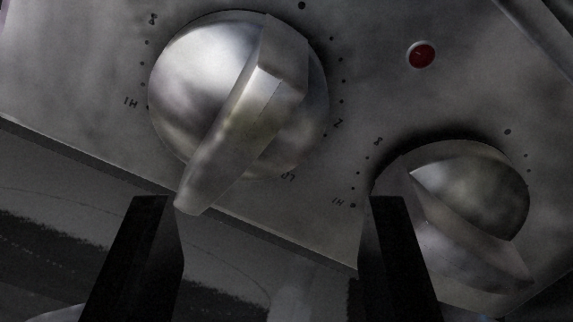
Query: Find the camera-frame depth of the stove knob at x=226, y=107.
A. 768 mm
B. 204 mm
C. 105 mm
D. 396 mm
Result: C
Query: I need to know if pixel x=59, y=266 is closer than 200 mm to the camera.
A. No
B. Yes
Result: A
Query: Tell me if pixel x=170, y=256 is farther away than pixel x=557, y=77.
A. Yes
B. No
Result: B
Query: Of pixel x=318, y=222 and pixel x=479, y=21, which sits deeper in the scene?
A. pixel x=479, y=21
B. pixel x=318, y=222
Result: B
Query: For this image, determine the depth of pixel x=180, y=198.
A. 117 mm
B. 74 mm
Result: A
